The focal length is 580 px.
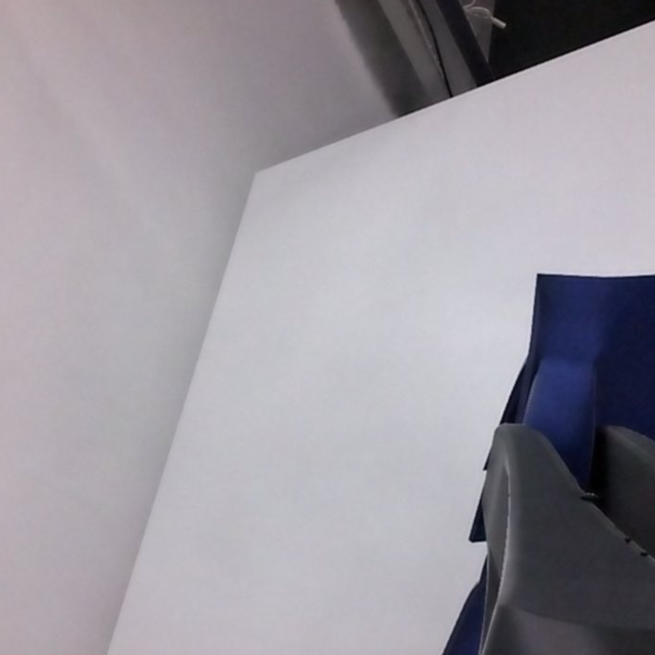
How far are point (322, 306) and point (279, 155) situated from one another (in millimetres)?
399

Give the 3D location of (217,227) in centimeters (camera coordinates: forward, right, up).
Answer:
(81.9, -15.2, 13.5)

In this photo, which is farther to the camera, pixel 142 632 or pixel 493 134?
pixel 493 134

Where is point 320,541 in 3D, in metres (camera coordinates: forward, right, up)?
(0.504, -0.007, -0.191)

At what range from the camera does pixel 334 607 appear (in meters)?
0.463

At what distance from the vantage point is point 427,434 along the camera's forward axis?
0.502 meters

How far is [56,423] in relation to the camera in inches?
22.80

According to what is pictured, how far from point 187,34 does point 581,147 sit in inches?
21.48

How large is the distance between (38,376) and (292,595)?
1.071ft

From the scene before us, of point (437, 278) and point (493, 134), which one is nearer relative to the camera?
point (437, 278)

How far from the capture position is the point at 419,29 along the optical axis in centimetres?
124.2

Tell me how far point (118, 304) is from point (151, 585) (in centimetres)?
31.1

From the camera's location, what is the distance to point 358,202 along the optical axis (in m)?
0.720

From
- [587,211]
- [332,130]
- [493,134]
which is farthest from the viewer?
[332,130]

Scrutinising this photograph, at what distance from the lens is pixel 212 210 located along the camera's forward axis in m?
0.817

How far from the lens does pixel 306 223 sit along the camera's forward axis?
0.758 meters

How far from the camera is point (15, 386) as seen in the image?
1.810ft

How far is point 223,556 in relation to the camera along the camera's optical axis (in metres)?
0.555

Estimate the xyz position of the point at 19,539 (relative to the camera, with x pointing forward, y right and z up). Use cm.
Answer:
(52.9, -29.1, -19.9)

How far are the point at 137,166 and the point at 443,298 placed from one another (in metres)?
0.406

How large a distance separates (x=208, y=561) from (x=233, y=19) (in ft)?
2.539

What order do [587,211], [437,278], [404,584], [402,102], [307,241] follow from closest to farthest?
[404,584], [587,211], [437,278], [307,241], [402,102]

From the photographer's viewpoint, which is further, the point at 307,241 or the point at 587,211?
the point at 307,241
